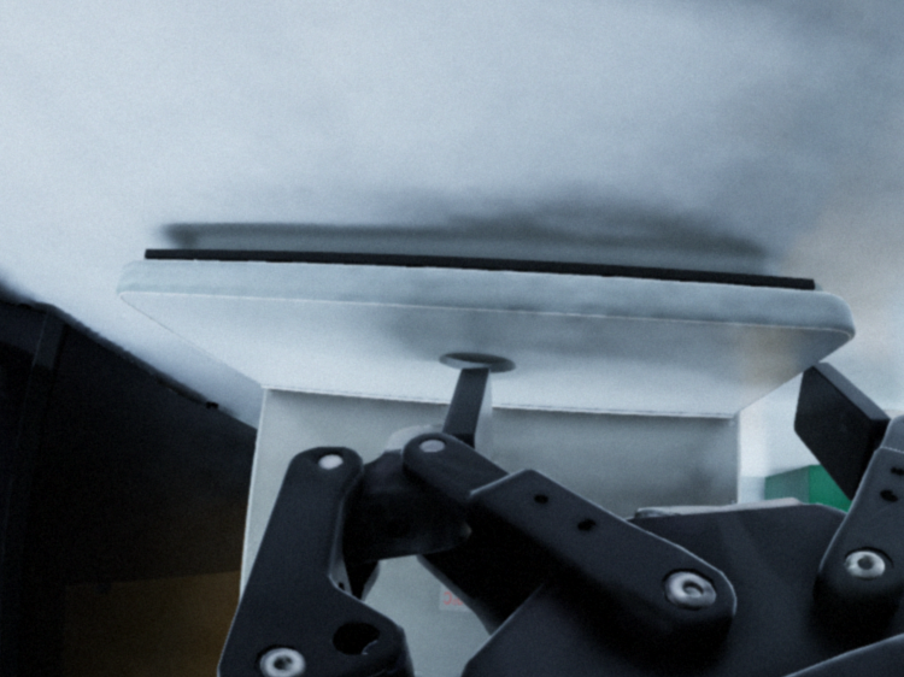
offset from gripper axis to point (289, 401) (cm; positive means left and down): [+12.1, +2.9]
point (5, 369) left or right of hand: left
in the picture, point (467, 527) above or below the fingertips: below
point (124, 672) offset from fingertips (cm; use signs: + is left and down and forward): [+26.0, +20.1, +2.1]
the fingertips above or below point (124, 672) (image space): above
